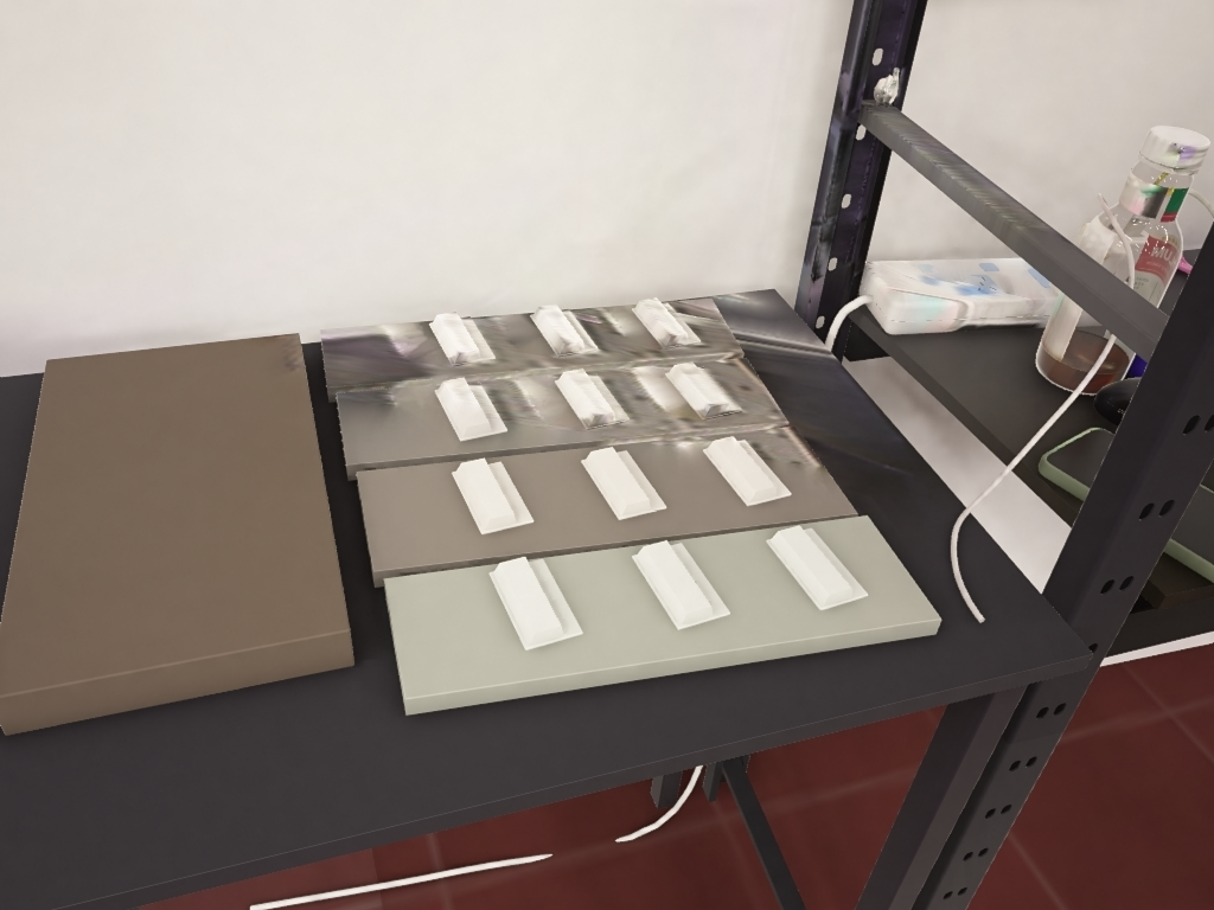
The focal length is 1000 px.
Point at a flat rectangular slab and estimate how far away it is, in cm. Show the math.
Location: (547, 642)
Opposite edges: (394, 647), (905, 568)
Size in the image = √((905 − 394)² + (647 − 568)²) = 517 px
Physical size ≈ 30.7 cm
Distance from the camera = focal length × physical size ÷ size in the image = 1000 × 30.7 ÷ 517 = 59.4 cm
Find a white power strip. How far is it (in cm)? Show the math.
Location: (988, 281)
Opposite edges: (873, 297), (1056, 293)
Size in the image = √((1056 − 873)² + (297 − 293)²) = 183 px
Physical size ≈ 16.1 cm
Distance from the camera = focal length × physical size ÷ size in the image = 1000 × 16.1 ÷ 183 = 88.0 cm
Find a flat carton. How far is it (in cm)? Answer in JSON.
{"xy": [131, 562], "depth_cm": 55.2}
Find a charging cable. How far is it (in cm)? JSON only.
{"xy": [964, 514], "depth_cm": 67.5}
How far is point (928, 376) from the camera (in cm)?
81.4
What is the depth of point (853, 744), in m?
1.47
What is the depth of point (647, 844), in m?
1.32
